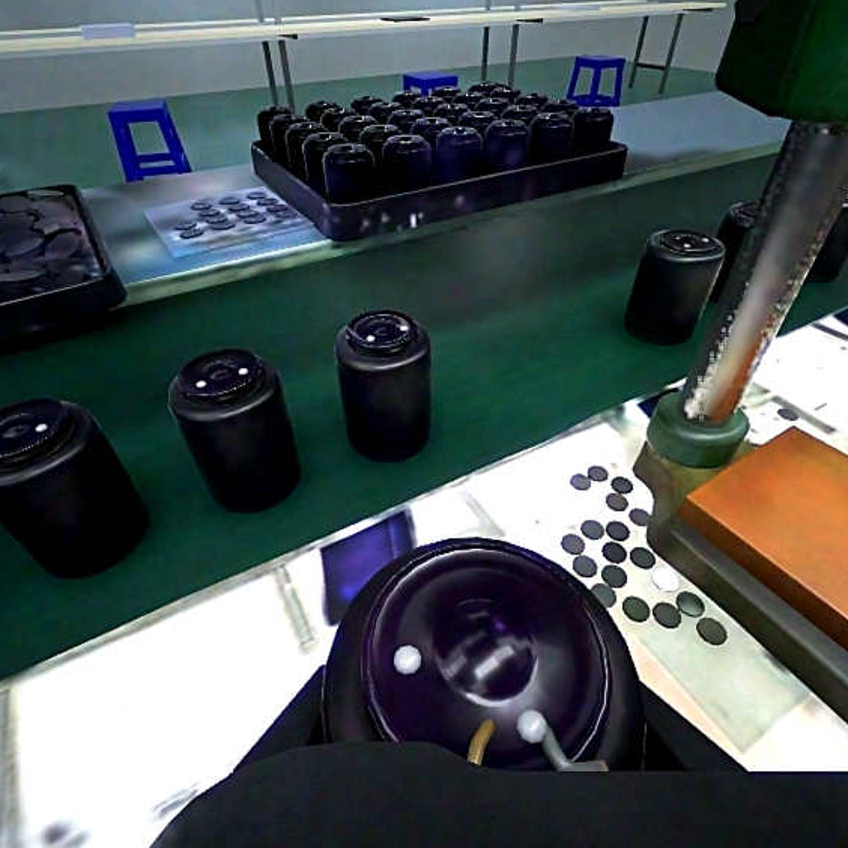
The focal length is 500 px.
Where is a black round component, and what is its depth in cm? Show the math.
Location: (551, 647)
Endpoints: (367, 623), (613, 688)
Apparent size = √((613 − 367)² + (688 − 623)²) = 254 px
True size ≈ 4.5 cm
Depth = focal length × true size / apparent size = 500 × 4.5 / 254 = 8.9 cm
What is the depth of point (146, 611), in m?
0.273
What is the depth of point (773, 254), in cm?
21.3
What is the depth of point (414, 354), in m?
0.307
